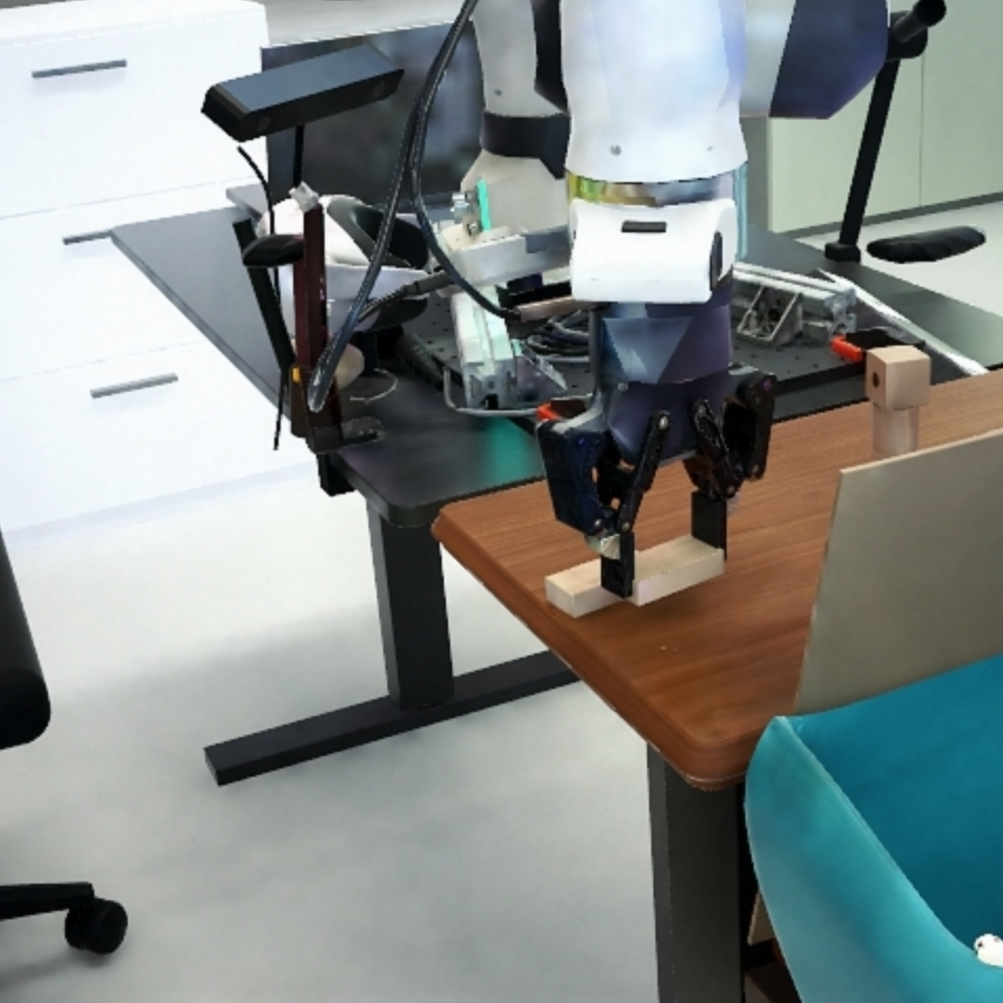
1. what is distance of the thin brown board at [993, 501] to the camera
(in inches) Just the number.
28.5
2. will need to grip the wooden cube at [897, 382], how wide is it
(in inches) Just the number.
1.5
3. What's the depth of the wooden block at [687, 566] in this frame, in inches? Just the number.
35.0
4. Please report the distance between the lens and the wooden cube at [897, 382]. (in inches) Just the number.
39.0
